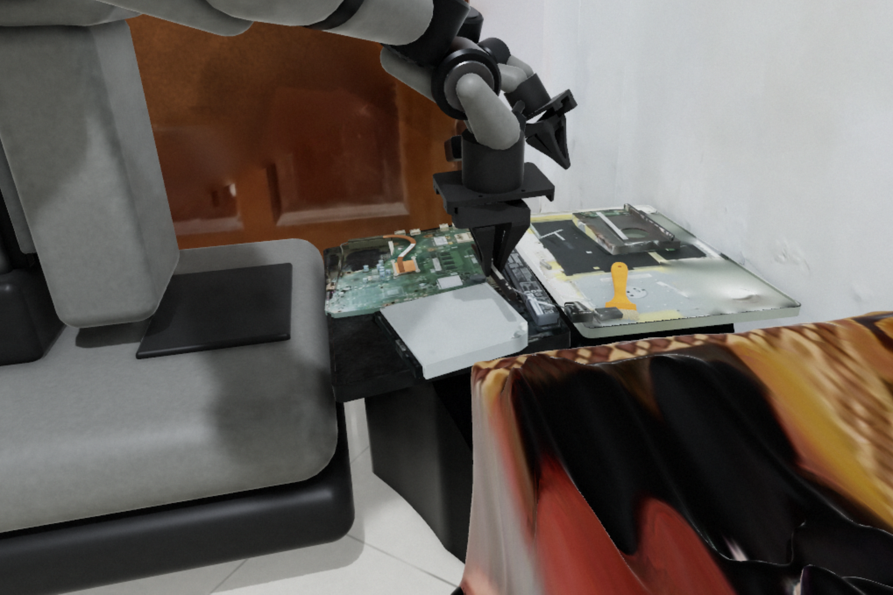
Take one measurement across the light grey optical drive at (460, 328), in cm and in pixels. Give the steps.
True size ≈ 12.7 cm
Edges: (393, 346), (519, 314)
Apparent size = √((519 − 393)² + (346 − 314)²) = 130 px
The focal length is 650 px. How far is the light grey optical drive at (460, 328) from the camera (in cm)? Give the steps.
Distance from the camera = focal length × true size ÷ apparent size = 650 × 12.7 ÷ 130 = 63.5 cm
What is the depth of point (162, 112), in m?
1.052
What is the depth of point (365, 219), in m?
1.205
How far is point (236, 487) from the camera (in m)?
0.570
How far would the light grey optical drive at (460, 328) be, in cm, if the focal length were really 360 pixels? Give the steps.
Distance from the camera = focal length × true size ÷ apparent size = 360 × 12.7 ÷ 130 = 35.2 cm
